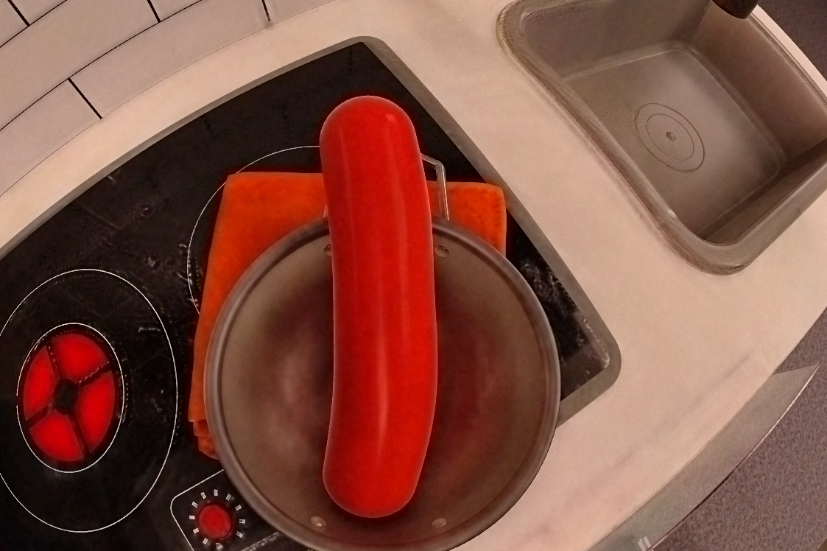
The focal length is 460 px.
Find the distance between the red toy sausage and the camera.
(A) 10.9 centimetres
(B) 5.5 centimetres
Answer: (A)
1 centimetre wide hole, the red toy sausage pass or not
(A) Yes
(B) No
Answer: (B)
